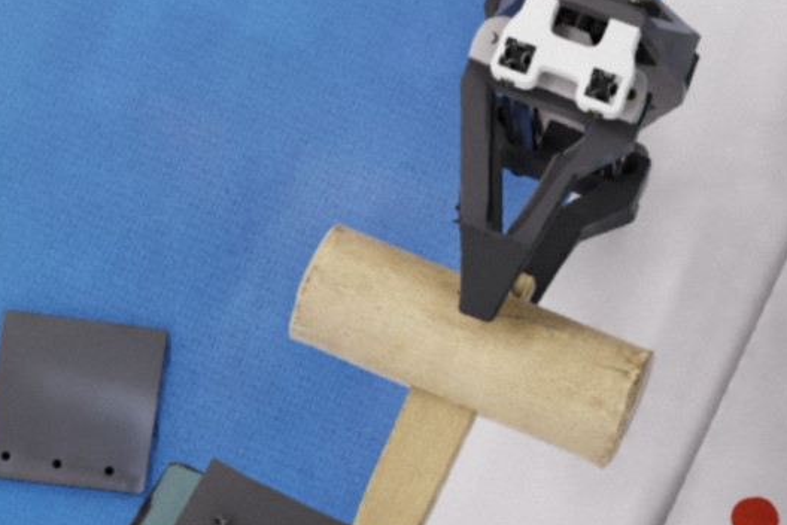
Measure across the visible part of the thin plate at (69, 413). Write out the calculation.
Real span ≈ 6.3 cm
Opposite edges: (60, 486), (84, 319)
Span in pixels = √((84 - 60)² + (486 - 319)²) = 169 px
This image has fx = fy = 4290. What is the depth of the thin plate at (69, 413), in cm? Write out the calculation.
Distance from the camera = focal length · real span / span in pixels = 4290 · 6.3 / 169 = 159.9 cm
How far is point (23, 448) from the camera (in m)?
1.582
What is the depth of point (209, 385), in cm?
158.9
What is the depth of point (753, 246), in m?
1.582
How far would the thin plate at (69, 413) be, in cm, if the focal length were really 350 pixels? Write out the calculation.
Distance from the camera = focal length · real span / span in pixels = 350 · 6.3 / 169 = 13.0 cm
